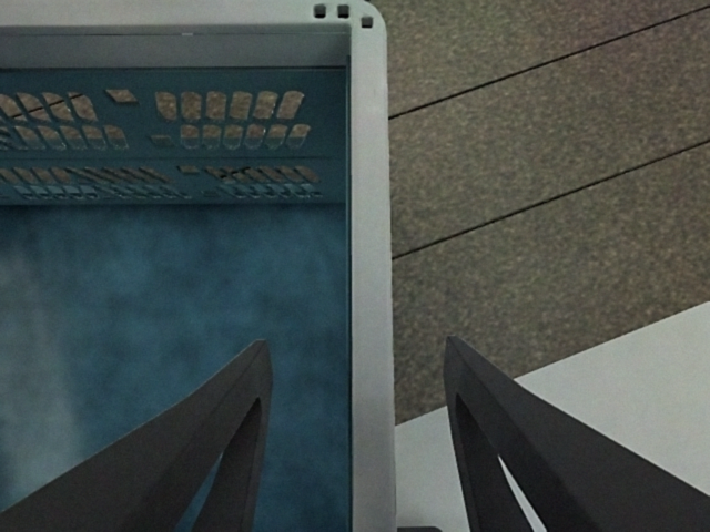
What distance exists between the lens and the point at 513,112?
0.279 meters

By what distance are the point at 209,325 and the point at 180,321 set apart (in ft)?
0.054

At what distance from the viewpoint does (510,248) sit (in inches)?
10.32

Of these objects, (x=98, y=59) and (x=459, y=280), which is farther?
(x=459, y=280)

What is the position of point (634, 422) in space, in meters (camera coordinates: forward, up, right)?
(0.878, -0.312, 0.554)

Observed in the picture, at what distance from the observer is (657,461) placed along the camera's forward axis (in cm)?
86.4

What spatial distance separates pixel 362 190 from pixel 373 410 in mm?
53

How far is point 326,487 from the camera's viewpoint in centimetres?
23.3

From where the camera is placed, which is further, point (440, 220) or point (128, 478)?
point (440, 220)

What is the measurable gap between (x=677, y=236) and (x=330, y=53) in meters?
0.242

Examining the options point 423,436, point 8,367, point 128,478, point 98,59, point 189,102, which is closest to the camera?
point 128,478

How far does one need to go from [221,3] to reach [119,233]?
179mm

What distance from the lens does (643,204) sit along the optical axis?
26.7 centimetres

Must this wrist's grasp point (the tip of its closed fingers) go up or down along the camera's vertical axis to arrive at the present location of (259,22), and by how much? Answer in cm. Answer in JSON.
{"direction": "up", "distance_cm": 9.1}

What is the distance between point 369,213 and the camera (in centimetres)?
11.1

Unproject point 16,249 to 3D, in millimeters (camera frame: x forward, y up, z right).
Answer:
(259, 9, -198)

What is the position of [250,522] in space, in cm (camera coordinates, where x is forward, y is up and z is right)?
(9.7, -5.6, -2.3)

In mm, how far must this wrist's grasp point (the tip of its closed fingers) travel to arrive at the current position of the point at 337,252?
144

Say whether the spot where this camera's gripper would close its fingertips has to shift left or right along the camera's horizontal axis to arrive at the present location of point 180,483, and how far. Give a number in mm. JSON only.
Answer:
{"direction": "left", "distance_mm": 25}

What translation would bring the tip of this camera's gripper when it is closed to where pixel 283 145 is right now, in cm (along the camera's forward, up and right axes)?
(7.2, 7.5, -3.1)

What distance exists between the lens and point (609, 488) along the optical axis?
0.175 feet

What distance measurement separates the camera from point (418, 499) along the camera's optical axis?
852 mm

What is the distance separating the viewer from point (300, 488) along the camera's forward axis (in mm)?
233

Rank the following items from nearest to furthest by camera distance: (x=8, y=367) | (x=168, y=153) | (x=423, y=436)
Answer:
(x=168, y=153) → (x=8, y=367) → (x=423, y=436)

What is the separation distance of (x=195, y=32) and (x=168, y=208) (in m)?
0.157

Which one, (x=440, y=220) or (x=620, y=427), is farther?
(x=620, y=427)
